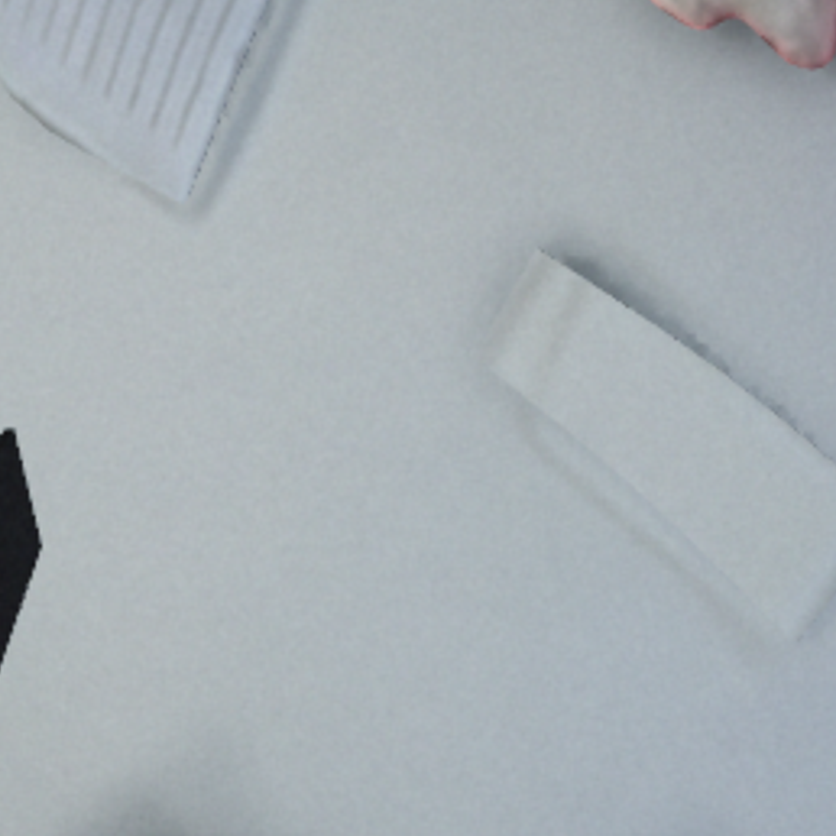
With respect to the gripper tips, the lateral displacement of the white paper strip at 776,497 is 1.4 inches to the right.
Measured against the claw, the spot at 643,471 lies right.
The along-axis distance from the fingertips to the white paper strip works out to 4.0 inches.
